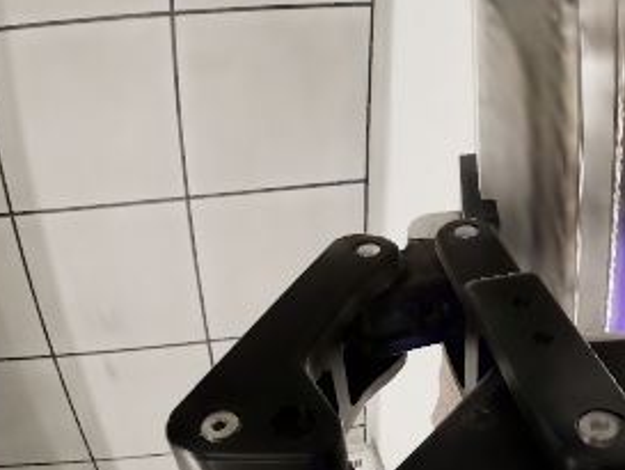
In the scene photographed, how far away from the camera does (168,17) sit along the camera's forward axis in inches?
24.62

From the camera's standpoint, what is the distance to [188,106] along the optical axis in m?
0.678

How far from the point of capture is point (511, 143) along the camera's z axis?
131mm

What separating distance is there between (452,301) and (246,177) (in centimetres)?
62.0

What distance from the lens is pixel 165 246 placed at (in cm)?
75.9

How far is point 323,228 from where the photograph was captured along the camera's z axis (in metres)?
0.783

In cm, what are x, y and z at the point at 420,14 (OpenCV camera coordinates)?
(8.4, -17.7, 52.0)

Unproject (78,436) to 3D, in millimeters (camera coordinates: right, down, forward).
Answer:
(-333, 283, 891)

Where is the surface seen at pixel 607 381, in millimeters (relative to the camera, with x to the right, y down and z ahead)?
(37, 20, 79)

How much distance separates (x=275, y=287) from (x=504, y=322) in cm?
72.8

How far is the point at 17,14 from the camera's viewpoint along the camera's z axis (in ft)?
1.954

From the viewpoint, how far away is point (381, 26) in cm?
63.7

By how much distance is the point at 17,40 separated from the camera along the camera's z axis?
1.997 ft

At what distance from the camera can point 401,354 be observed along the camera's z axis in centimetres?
13.0
